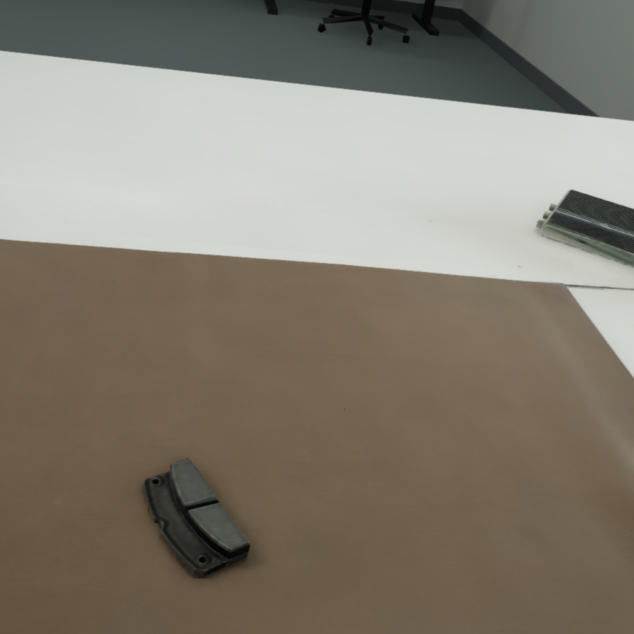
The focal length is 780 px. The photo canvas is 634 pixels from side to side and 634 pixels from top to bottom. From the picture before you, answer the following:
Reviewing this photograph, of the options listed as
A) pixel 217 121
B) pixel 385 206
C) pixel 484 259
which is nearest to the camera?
pixel 484 259

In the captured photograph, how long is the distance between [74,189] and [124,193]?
0.06 metres

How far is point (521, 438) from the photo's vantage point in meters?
0.64

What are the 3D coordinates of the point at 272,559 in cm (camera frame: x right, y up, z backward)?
(-2.9, -15.5, -49.2)

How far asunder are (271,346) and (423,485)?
0.20 meters

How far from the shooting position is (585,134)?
1.44 meters

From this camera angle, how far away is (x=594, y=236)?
0.98 metres

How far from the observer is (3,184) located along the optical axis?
89.0 centimetres

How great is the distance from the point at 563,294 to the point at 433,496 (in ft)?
1.28

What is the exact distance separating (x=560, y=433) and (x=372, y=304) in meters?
0.22

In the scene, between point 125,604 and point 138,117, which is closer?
point 125,604

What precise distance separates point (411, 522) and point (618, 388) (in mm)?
300

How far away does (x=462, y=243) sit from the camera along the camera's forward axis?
0.95 m

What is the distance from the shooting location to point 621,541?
558 mm

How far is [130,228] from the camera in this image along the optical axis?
84.7 centimetres

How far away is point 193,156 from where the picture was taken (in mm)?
1052

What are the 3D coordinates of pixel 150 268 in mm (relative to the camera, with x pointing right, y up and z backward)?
(-166, 49, -774)

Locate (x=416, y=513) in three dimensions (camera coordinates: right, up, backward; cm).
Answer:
(7.1, -13.9, -54.7)

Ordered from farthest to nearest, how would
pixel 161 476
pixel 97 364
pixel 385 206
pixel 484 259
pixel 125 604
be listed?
1. pixel 385 206
2. pixel 484 259
3. pixel 97 364
4. pixel 161 476
5. pixel 125 604

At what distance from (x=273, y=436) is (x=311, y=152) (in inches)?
25.05

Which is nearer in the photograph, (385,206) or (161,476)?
(161,476)

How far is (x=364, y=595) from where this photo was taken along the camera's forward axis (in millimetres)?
479

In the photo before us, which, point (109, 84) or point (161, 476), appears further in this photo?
point (109, 84)
